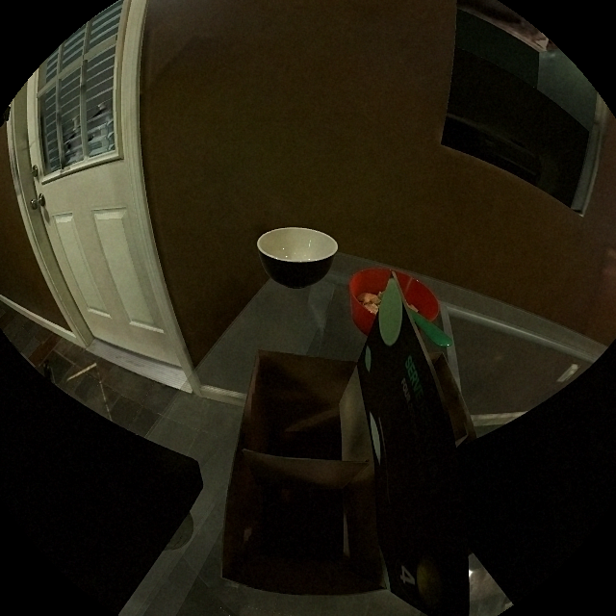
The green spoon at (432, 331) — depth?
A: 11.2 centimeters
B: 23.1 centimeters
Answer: B
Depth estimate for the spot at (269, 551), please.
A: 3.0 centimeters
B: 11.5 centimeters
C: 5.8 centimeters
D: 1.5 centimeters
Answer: B
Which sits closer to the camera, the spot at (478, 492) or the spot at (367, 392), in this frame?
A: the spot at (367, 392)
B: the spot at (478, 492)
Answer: B
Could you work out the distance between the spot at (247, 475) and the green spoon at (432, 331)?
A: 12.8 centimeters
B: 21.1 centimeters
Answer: B
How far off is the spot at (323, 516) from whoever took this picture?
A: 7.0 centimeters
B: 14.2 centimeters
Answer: B
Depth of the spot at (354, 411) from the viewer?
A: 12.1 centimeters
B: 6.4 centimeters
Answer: A
